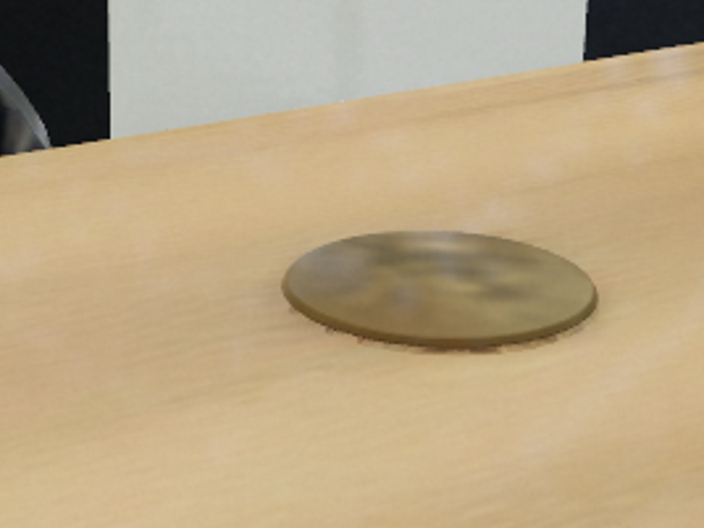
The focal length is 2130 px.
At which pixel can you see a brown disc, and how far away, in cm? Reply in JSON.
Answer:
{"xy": [537, 303], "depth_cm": 33.6}

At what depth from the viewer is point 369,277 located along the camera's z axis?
344mm

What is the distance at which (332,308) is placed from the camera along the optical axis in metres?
0.331

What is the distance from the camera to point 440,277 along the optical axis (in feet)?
1.132

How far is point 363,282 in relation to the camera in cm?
34.2

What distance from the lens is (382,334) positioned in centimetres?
32.3

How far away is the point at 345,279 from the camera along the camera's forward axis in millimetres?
343

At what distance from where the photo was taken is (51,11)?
1.204 meters
